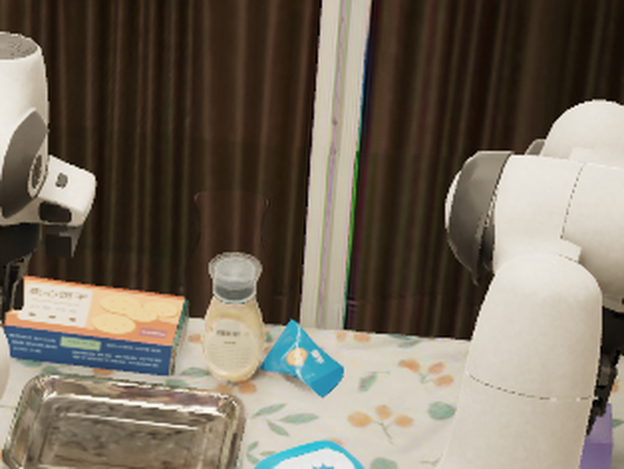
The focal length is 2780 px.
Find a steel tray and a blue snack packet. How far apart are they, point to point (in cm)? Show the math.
Steel tray: pixel (88, 420), depth ≈ 312.3 cm
Blue snack packet: pixel (318, 374), depth ≈ 317.9 cm
Difference across the image ≈ 26.7 cm
Depth difference = 317.9 - 312.3 = 5.6 cm
Distance = √(difference across the image² + depth difference²) = √(26.7² + 5.6²) = 27.3 cm
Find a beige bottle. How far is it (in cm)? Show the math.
Pixel: (235, 326)
Opposite edges: (201, 337), (264, 337)
Span in pixels = 264 - 201 = 63 px
True span ≈ 7.1 cm
Depth = focal length · true span / span in pixels = 2780 · 7.1 / 63 = 313.3 cm
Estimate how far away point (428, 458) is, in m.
3.079
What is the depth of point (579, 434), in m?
2.336
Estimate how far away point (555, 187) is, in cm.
235.9
